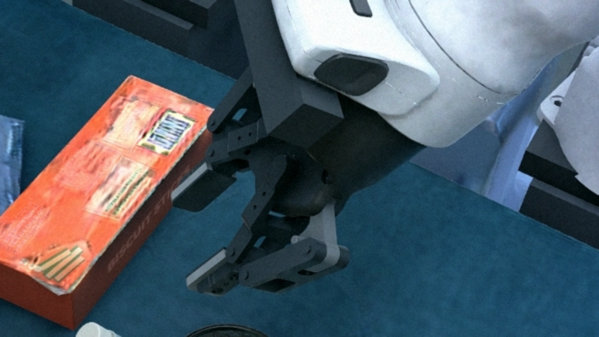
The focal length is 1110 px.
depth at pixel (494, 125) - 1.114 m
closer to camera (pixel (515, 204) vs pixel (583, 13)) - pixel (583, 13)
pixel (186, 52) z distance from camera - 1.109 m
